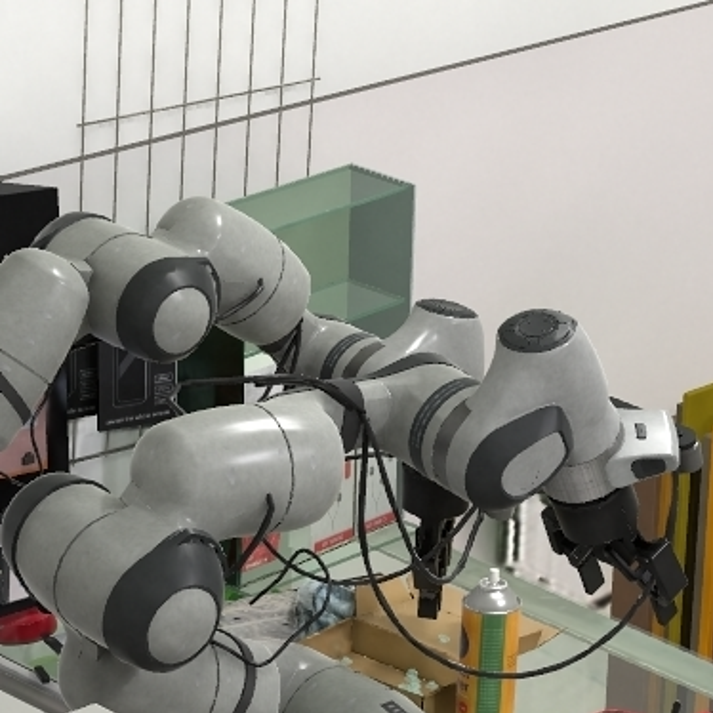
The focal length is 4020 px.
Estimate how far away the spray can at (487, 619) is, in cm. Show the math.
Actual span ≈ 6.3 cm
Edges: (461, 618), (520, 621)
Apparent span = sqrt((520 - 461)^2 + (621 - 618)^2) = 59 px
Depth = focal length * actual span / apparent span = 4020 * 6.3 / 59 = 429.3 cm
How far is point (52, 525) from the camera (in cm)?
327.5
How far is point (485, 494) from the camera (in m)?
3.499
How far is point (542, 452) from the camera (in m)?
3.505
